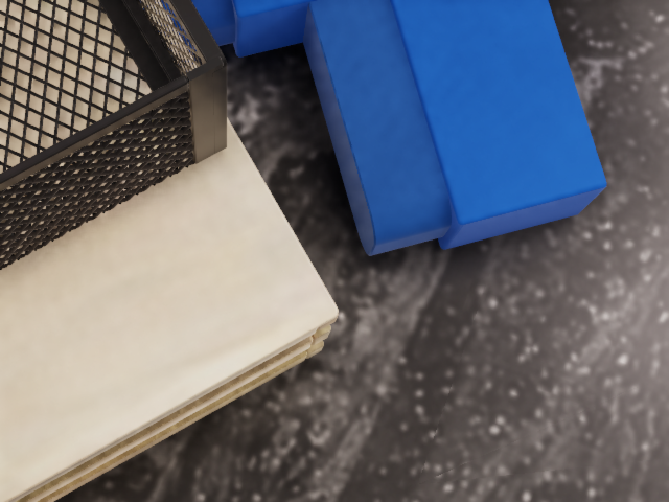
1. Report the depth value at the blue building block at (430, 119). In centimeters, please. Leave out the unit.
35.6
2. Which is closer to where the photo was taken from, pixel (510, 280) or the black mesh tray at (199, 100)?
black mesh tray at (199, 100)
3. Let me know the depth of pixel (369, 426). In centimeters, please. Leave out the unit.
37.2
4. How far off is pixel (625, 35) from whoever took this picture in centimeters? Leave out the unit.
39.8
